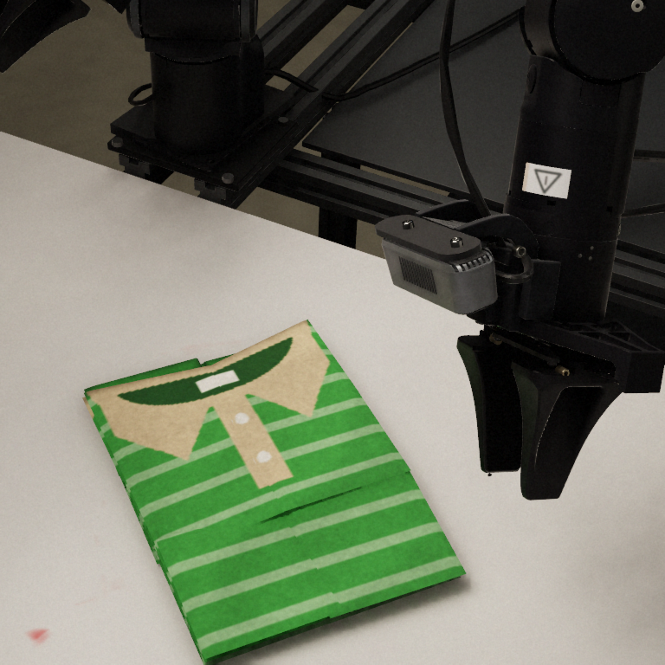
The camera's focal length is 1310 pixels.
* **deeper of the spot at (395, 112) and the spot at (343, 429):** the spot at (395, 112)
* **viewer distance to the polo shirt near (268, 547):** 77.5 cm
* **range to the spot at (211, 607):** 74.4 cm
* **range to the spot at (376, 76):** 123.5 cm
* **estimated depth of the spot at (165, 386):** 86.9 cm
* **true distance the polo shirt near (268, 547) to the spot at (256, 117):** 45.0 cm
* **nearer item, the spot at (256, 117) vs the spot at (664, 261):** the spot at (256, 117)
